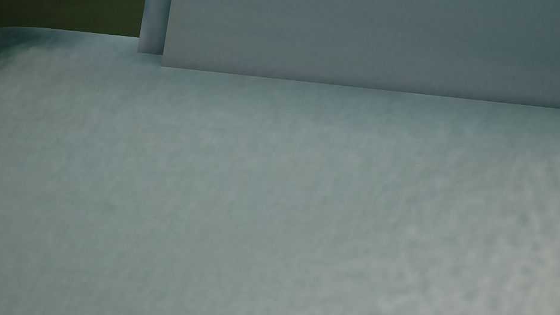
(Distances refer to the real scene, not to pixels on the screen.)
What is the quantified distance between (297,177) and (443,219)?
0.067 m

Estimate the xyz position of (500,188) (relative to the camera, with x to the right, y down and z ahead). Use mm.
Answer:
(88, 12, 935)

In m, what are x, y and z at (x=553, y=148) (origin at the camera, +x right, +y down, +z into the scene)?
(0.113, -0.004, 0.971)

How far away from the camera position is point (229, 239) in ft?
2.925

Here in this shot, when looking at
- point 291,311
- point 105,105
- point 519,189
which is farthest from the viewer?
point 105,105

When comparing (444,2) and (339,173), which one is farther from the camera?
(444,2)

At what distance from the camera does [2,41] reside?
1.069 meters

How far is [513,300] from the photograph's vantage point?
851 millimetres

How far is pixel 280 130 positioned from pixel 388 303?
0.508 feet

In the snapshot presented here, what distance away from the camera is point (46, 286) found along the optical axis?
2.806ft

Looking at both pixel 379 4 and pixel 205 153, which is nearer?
pixel 205 153

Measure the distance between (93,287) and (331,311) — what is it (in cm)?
8.8

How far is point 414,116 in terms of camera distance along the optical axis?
99.8 centimetres

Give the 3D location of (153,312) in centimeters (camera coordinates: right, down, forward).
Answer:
(-4.5, 5.5, 83.9)

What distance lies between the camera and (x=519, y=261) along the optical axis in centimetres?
87.9

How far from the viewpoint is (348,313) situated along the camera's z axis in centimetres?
84.0

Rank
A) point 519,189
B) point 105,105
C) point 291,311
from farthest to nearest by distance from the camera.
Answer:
1. point 105,105
2. point 519,189
3. point 291,311

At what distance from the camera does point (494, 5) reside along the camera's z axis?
3.350 ft

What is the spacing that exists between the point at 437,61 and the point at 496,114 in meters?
0.039

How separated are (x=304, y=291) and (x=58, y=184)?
0.130 meters

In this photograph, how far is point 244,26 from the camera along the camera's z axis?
1.039 metres

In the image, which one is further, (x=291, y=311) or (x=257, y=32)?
(x=257, y=32)

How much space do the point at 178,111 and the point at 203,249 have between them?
0.418ft
